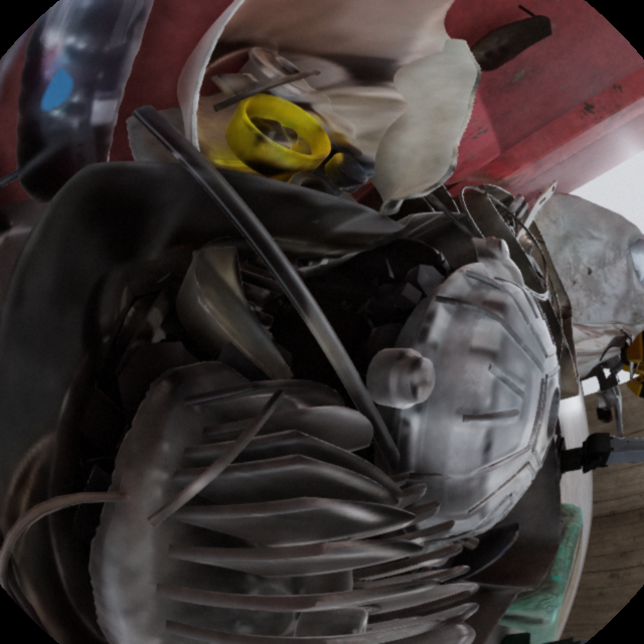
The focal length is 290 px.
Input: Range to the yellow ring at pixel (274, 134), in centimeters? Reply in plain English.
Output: From the lens, the yellow ring at pixel (274, 134) is about 12.3 centimetres away.
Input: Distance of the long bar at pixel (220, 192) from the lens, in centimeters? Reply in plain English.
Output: The scene depth at the long bar at pixel (220, 192) is 7.1 centimetres.
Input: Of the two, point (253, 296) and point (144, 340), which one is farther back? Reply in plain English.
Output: Checking point (253, 296) against point (144, 340), the farther from the camera turns out to be point (253, 296).
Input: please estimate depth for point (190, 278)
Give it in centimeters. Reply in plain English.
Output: The camera sees point (190, 278) at a depth of 9.7 centimetres.
